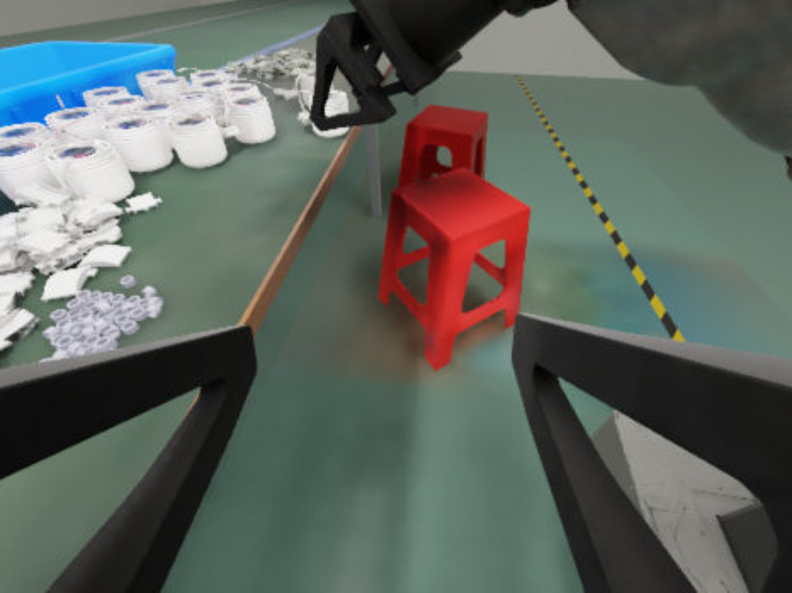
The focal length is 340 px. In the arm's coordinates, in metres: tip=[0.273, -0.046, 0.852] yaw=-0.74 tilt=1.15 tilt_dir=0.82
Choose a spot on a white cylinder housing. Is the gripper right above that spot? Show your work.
White cylinder housing: pixel (90, 162)
Where the gripper would land: below the picture
Error right in the picture ≈ -0.299 m
Error up in the picture ≈ 0.250 m
Picture right, in the arm's axes = (cos(yaw), sin(yaw)) = (cos(-0.74), sin(-0.74)) = (0.738, -0.674)
Picture up, in the arm's axes = (-sin(yaw), cos(yaw)) = (0.674, 0.738)
Move = error right * picture right + error up * picture up = -0.299 * (0.738, -0.674) + 0.250 * (0.674, 0.738) = (-0.052, 0.386) m
New position = tip + move = (0.273, -0.046) + (-0.052, 0.386) = (0.221, 0.340) m
Distance to move = sqrt((-0.052)^2 + 0.386^2) = 0.389 m
Lined up (within 0.02 m)? 0.389 >= 0.02, so no
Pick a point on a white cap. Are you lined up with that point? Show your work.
White cap: pixel (39, 197)
Where the gripper would land: below the picture
Error right in the picture ≈ -0.341 m
Error up in the picture ≈ 0.222 m
Picture right, in the arm's axes = (cos(yaw), sin(yaw)) = (cos(-0.74), sin(-0.74)) = (0.738, -0.674)
Picture up, in the arm's axes = (-sin(yaw), cos(yaw)) = (0.674, 0.738)
Move = error right * picture right + error up * picture up = -0.341 * (0.738, -0.674) + 0.222 * (0.674, 0.738) = (-0.102, 0.394) m
New position = tip + move = (0.273, -0.046) + (-0.102, 0.394) = (0.171, 0.348) m
Distance to move = sqrt((-0.102)^2 + 0.394^2) = 0.407 m
Lined up (within 0.02 m)? 0.407 >= 0.02, so no
